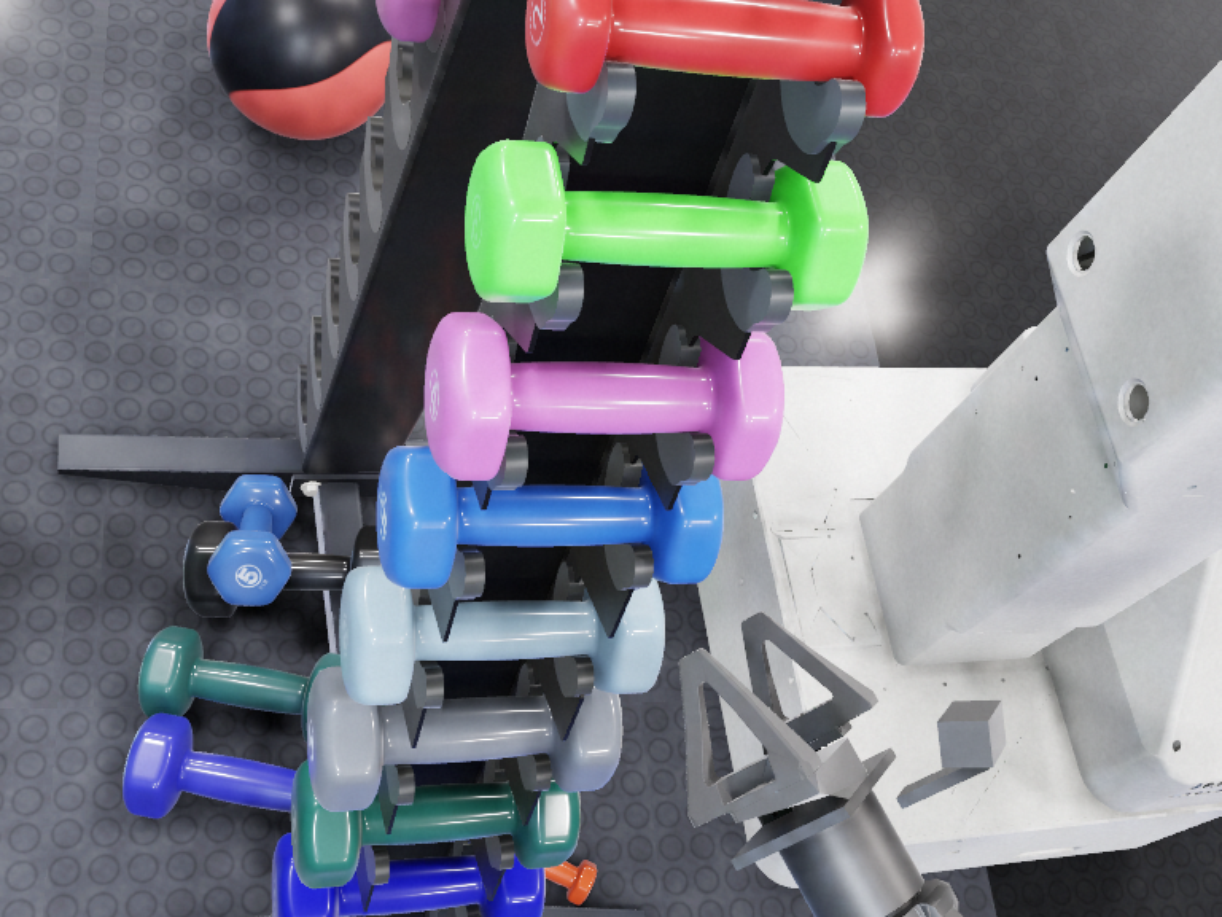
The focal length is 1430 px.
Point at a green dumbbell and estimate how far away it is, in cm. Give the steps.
Location: (812, 220)
Edges: (464, 220), (868, 230)
Size in the image = sqrt((868 - 464)^2 + (230 - 220)^2) = 404 px
Real size: about 16.1 cm
Depth = focal length * real size / size in the image = 1430 * 16.1 / 404 = 57.0 cm
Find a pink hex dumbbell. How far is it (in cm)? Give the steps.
Location: (470, 368)
Edges: (425, 396), (784, 396)
Size in the image = 784 - 425 = 359 px
Real size: about 16.2 cm
Depth = focal length * real size / size in the image = 1430 * 16.2 / 359 = 64.5 cm
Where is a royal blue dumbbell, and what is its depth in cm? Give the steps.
Location: (159, 790)
Edges: (126, 765), (273, 765)
Size in the image = 273 - 126 = 147 px
Real size: about 13.0 cm
Depth = focal length * real size / size in the image = 1430 * 13.0 / 147 = 126.5 cm
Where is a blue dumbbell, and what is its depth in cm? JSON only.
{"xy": [252, 564], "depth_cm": 134.5}
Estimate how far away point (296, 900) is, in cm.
106.4
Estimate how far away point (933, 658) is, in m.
1.375
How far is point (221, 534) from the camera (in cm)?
140.9
